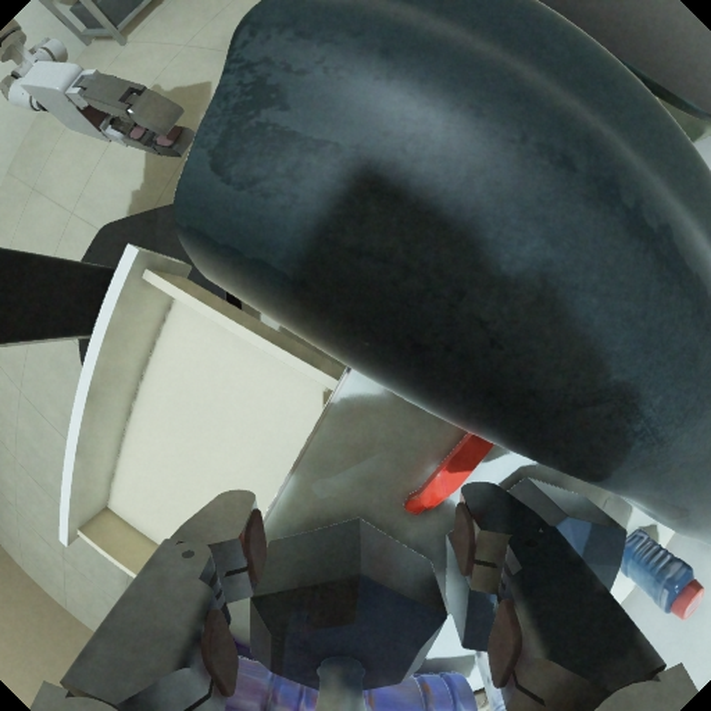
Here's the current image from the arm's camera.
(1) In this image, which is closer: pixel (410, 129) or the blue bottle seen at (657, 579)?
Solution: Pixel (410, 129)
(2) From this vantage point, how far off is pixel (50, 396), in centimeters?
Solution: 102.6 centimeters
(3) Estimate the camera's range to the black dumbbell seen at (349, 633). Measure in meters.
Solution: 0.144 meters
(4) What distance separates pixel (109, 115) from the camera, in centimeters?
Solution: 27.5 centimeters
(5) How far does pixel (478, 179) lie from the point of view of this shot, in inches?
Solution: 3.5 inches
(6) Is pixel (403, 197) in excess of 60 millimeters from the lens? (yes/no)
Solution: Yes
